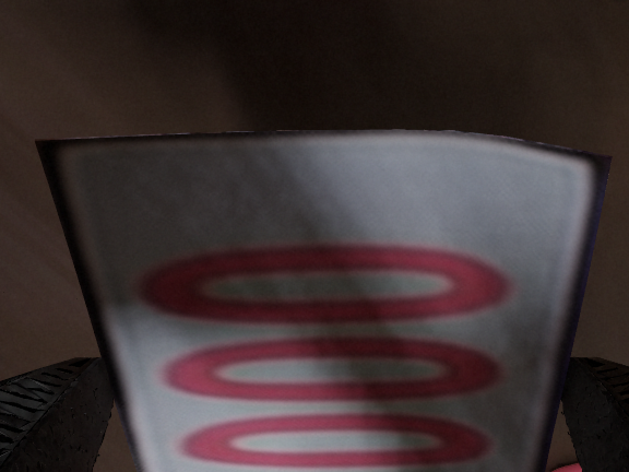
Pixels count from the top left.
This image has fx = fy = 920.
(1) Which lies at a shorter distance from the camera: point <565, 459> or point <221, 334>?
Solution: point <221, 334>
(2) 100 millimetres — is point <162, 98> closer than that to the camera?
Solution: no
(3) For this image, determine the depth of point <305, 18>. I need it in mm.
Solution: 264 millimetres
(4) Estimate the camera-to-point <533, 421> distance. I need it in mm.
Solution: 177 millimetres
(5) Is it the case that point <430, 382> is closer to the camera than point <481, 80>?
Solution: yes
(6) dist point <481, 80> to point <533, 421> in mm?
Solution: 130 millimetres
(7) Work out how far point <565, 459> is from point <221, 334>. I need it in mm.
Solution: 287 millimetres
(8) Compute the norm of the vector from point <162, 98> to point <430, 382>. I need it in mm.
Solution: 148 millimetres
